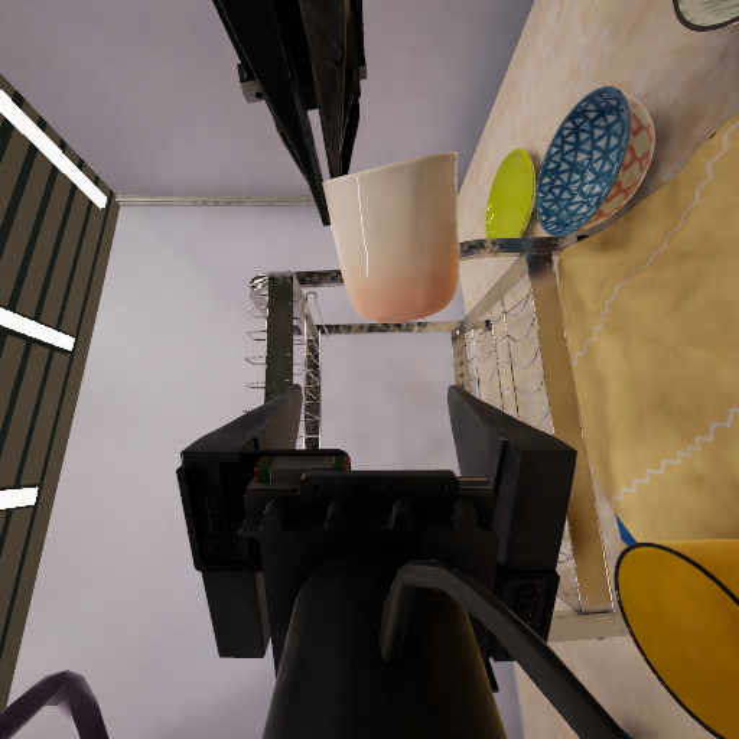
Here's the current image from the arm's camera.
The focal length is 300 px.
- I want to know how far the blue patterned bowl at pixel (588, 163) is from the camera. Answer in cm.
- 32.5 cm
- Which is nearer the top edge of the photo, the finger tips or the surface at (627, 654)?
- the finger tips
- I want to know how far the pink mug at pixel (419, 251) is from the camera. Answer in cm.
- 17.9 cm
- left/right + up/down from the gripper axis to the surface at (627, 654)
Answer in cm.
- 26.4 cm right, 29.5 cm down
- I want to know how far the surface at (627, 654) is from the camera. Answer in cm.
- 31.5 cm
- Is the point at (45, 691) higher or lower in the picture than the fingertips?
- lower
